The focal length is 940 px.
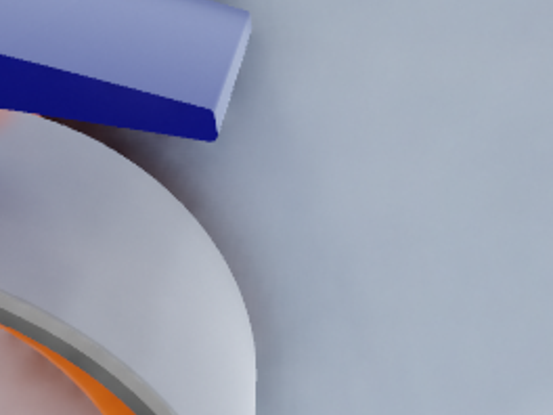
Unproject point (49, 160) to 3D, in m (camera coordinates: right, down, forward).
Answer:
(-0.027, -0.006, 0.116)

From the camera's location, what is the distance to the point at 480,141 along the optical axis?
0.13 metres

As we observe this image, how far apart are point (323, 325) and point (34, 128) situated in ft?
0.17

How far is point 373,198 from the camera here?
13.6cm

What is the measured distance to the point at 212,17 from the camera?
0.12 metres

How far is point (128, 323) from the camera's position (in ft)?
0.31

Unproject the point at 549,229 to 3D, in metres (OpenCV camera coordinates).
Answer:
(0.040, 0.003, 0.137)

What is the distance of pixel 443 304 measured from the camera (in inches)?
5.55

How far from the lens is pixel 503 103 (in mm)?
131

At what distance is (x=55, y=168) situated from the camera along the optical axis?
0.11 meters

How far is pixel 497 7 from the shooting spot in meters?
0.13

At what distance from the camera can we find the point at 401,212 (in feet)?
0.45

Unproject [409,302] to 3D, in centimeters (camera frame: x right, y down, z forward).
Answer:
(2.0, 1.4, 14.1)
